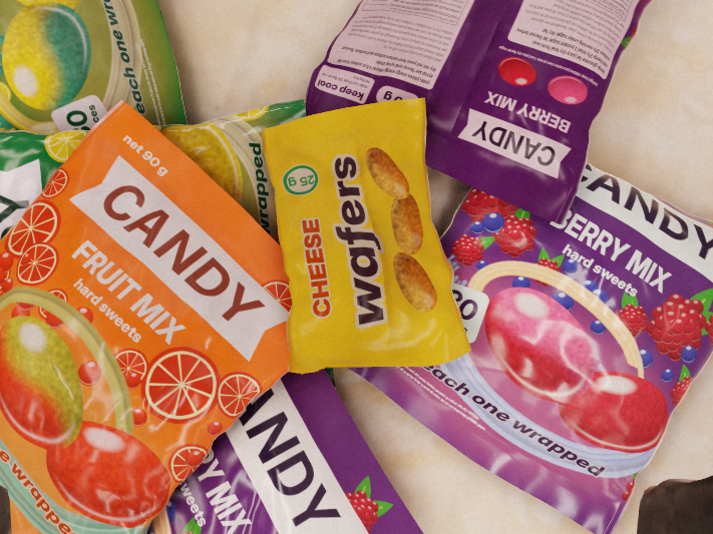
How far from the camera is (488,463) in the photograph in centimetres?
31.5

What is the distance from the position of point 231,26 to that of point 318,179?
10.4 cm

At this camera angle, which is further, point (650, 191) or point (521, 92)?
point (650, 191)

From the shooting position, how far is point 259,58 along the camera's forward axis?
0.360 meters

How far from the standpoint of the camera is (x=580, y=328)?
303 millimetres

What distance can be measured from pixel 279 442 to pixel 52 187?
136 mm

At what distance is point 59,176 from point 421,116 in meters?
0.149

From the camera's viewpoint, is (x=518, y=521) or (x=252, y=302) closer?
(x=252, y=302)

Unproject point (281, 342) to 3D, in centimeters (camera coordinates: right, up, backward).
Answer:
(-2.9, -2.9, -29.2)

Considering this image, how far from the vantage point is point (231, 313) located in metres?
0.290

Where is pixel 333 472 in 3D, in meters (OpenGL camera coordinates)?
(-0.009, -0.080, -0.293)

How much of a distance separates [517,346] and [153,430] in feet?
0.472

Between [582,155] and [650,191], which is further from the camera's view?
[650,191]

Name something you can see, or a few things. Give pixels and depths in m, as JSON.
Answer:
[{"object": "yellow snack bag", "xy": [359, 195], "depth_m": 0.305}, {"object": "orange snack bag", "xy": [86, 441], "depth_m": 0.274}]

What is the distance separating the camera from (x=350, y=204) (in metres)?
0.305

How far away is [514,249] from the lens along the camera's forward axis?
0.309 meters

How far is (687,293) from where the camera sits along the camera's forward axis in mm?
308

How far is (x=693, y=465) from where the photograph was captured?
325 millimetres
